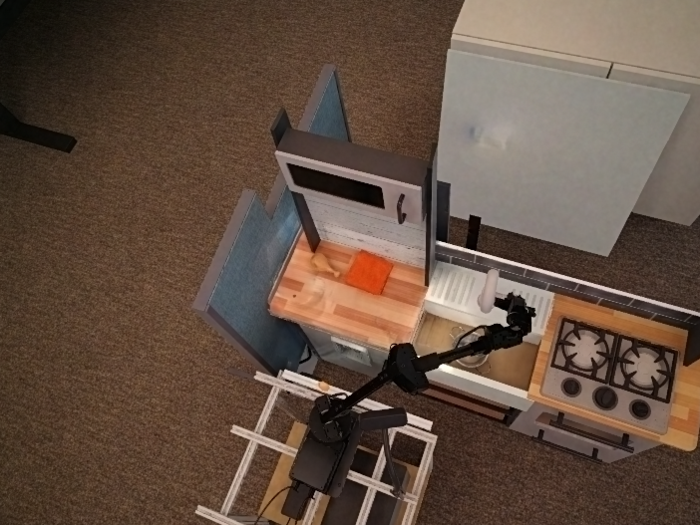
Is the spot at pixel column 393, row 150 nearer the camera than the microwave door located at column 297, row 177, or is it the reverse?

The microwave door located at column 297, row 177.

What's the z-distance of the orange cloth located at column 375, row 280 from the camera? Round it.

1.6 m.

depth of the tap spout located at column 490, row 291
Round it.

1.3 m.

